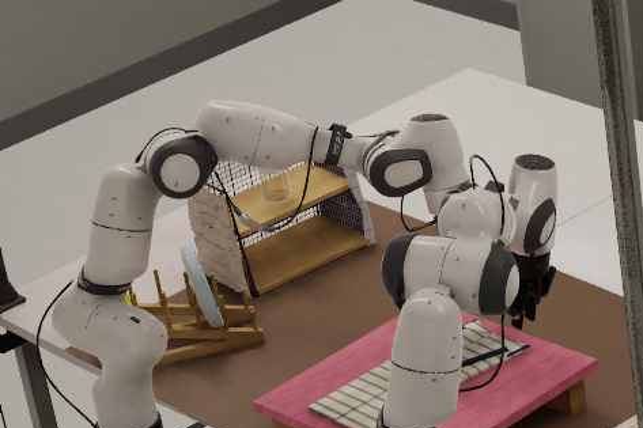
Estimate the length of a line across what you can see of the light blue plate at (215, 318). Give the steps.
Physical size ~ 17.3 cm
Edges: (184, 244), (217, 327)
Size in pixels = sqrt((217 - 184)**2 + (327 - 244)**2) = 89 px
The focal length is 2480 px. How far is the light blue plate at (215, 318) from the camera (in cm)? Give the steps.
Depth = focal length * physical size / size in pixels = 2480 * 17.3 / 89 = 482.1 cm
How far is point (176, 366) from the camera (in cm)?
484.7
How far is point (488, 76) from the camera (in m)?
5.908
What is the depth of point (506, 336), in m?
4.576
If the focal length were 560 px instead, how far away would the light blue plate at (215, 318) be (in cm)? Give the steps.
Depth = focal length * physical size / size in pixels = 560 * 17.3 / 89 = 108.9 cm
